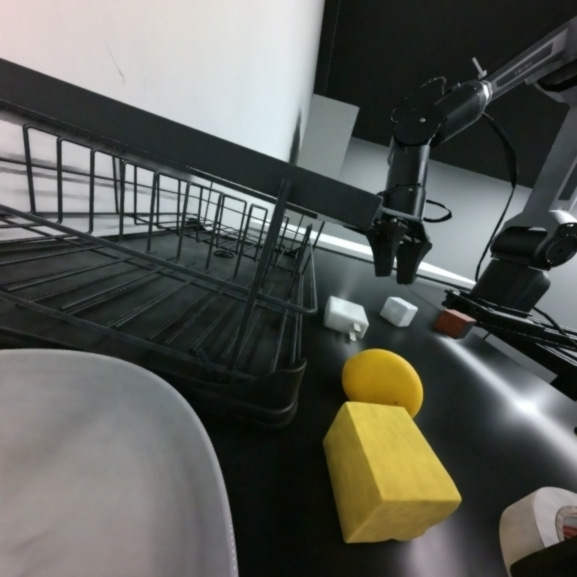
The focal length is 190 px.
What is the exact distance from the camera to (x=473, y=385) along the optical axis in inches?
7.68

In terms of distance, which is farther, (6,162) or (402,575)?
(6,162)

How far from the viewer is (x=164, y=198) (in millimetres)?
366

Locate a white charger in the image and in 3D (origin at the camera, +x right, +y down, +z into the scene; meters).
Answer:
(342, 311), at (0.063, 0.027, 0.220)

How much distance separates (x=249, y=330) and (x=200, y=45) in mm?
540

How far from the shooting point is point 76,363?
0.302 ft

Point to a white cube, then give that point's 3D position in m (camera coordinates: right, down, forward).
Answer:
[403,318], at (0.164, 0.043, 0.271)

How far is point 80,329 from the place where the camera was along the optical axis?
119 mm

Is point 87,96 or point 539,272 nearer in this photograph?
point 87,96

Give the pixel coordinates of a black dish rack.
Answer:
(154, 145)

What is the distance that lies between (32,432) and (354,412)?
0.13 m

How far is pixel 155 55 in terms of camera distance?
0.28m

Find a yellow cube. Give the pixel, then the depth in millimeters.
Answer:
[377, 487], 64 millimeters

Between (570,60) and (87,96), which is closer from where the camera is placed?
(87,96)

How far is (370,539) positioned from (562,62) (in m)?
0.57

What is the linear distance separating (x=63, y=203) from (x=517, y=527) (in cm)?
42.4

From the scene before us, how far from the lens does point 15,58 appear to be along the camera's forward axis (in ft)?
0.53

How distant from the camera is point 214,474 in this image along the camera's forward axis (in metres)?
0.07

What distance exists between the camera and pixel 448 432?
0.13 meters

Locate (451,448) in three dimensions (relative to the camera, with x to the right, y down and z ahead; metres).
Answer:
(0.107, 0.105, 0.123)

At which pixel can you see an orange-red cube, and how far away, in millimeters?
[448,321], 297 millimeters

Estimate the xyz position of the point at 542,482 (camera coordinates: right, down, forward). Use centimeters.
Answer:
(15.9, 12.1, 11.8)
